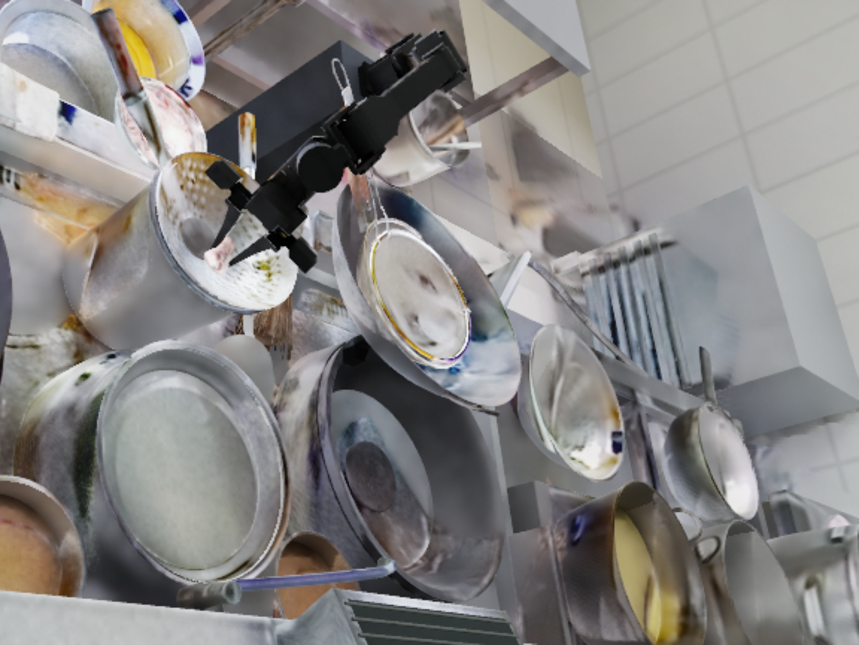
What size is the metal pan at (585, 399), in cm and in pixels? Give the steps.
Real size ~ 33.7 cm
Edge pixels: (533, 338), (605, 482)
Apparent size = sqrt((605 - 533)**2 + (482 - 338)**2) = 161 px
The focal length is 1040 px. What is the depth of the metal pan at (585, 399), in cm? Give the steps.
Distance from the camera = focal length * real size / apparent size = 1040 * 33.7 / 161 = 217.7 cm
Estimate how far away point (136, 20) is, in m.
1.967
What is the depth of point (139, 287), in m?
1.356
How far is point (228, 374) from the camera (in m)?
1.399
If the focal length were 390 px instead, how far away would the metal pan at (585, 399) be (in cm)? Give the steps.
Distance from the camera = focal length * real size / apparent size = 390 * 33.7 / 161 = 81.6 cm
